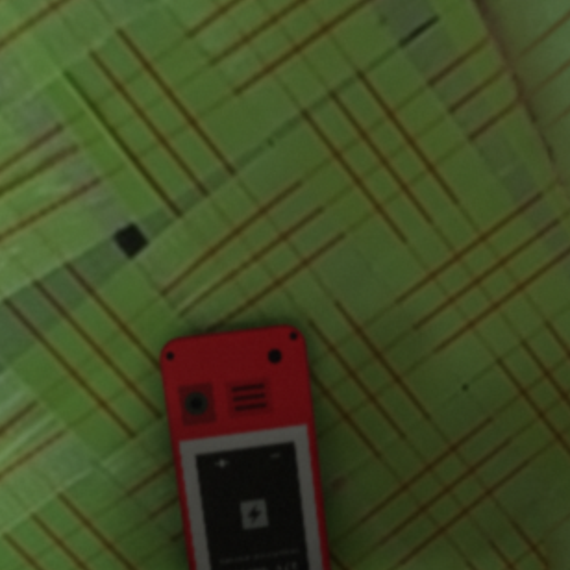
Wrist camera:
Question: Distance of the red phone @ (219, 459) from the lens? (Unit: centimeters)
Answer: about 15.4 centimeters

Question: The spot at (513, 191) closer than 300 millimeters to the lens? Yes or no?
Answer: yes

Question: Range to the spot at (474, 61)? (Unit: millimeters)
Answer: about 197 millimeters

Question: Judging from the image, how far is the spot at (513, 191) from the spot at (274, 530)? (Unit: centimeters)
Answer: about 13.8 centimeters

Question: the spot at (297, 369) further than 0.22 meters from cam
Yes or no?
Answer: no

